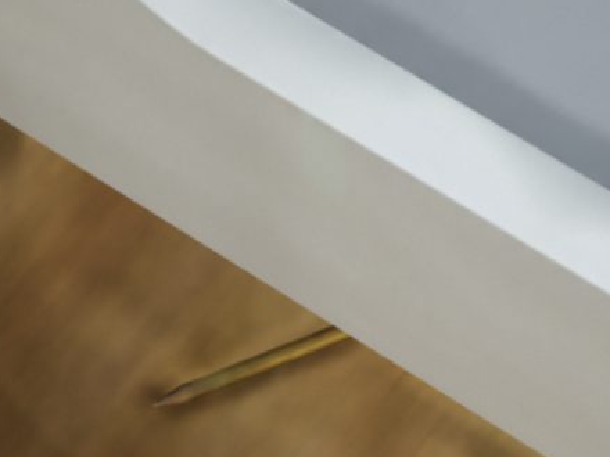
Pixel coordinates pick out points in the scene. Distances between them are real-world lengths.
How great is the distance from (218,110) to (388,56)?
7.1 centimetres

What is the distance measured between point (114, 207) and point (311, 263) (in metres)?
0.707

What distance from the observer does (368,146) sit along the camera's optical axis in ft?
1.907

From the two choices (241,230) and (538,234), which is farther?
(241,230)

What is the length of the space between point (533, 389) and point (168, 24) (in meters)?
0.093

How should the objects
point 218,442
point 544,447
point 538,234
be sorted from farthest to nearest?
point 218,442, point 544,447, point 538,234

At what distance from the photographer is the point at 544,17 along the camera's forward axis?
67.3 centimetres

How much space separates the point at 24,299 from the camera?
52.26 inches

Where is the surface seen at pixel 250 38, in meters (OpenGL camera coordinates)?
(-0.009, 0.032, -0.591)

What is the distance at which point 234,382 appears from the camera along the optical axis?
130.4 cm

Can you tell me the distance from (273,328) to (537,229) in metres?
0.747

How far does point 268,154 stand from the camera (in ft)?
2.002

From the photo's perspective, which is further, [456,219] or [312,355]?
[312,355]

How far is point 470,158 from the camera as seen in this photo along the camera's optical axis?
579 millimetres

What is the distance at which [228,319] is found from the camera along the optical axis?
1.320 m

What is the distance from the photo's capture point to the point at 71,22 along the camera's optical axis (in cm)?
61.8

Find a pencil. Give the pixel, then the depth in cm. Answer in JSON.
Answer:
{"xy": [258, 360], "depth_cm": 130.4}

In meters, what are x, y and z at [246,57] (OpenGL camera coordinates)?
(-0.010, 0.028, -0.590)
